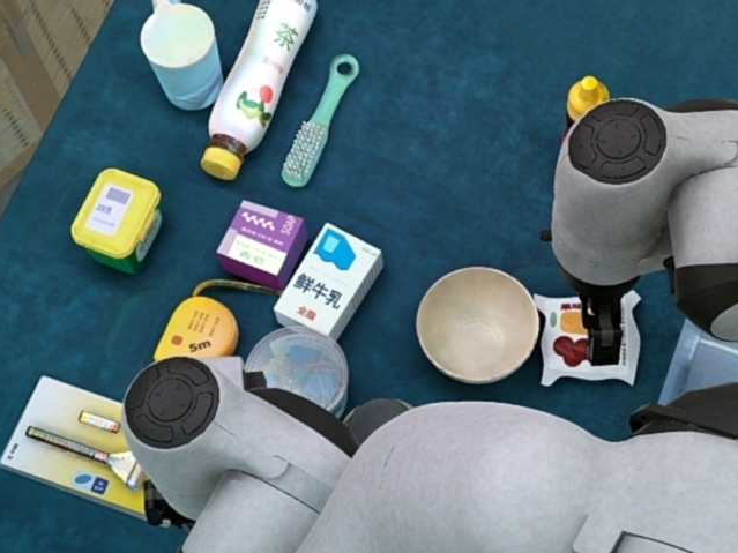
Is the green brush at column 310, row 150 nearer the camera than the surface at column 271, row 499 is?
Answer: no
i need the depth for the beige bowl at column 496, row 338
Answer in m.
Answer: 1.5 m
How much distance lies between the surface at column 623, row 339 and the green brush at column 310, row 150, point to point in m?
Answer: 0.4 m
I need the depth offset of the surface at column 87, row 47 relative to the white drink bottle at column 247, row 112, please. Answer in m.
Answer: 0.8 m
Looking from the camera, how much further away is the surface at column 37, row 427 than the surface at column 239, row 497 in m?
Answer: 0.4 m
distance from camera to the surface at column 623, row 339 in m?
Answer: 1.5 m
